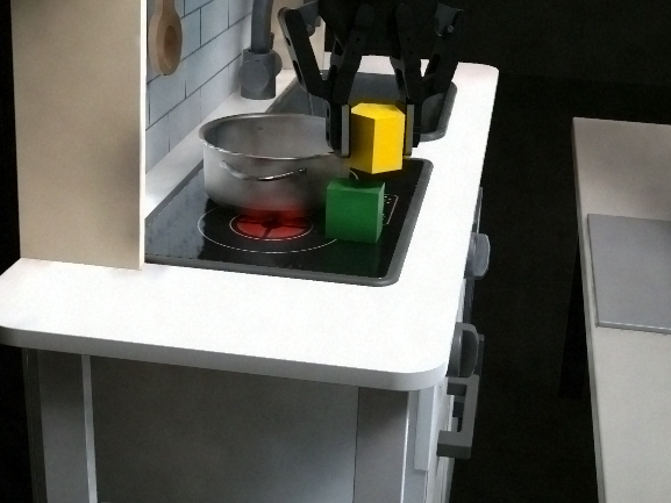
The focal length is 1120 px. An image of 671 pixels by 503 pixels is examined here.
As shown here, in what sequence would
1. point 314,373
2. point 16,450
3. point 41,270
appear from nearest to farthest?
1. point 314,373
2. point 41,270
3. point 16,450

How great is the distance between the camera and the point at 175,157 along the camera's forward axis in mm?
972

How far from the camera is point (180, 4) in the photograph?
974 mm

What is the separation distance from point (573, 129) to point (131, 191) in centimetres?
97.1

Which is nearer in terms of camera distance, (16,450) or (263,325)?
(263,325)

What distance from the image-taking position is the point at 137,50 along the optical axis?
687 millimetres

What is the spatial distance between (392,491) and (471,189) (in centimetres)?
32.5

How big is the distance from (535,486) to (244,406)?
2.722ft

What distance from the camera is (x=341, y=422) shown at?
2.501 ft

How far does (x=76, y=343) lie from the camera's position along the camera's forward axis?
658mm

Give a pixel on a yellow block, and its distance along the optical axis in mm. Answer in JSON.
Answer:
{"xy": [379, 151], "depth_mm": 772}

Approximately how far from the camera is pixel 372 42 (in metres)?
0.754

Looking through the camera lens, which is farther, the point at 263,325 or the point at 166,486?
the point at 166,486

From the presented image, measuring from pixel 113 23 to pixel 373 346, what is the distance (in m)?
0.253

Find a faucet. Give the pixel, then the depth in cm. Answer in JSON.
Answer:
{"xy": [255, 66], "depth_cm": 114.3}

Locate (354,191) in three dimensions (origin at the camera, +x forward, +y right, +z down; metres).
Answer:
(0.784, 0.013, -0.043)

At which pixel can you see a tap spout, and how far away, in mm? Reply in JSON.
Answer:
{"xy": [266, 1], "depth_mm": 1133}

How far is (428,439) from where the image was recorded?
2.475 ft

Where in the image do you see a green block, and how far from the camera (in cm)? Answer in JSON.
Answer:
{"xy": [361, 209], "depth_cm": 78.8}

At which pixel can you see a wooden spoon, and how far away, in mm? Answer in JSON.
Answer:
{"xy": [168, 48], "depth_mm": 888}

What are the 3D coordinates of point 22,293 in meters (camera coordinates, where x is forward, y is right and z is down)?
(0.707, -0.196, 0.026)

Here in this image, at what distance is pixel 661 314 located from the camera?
3.252ft
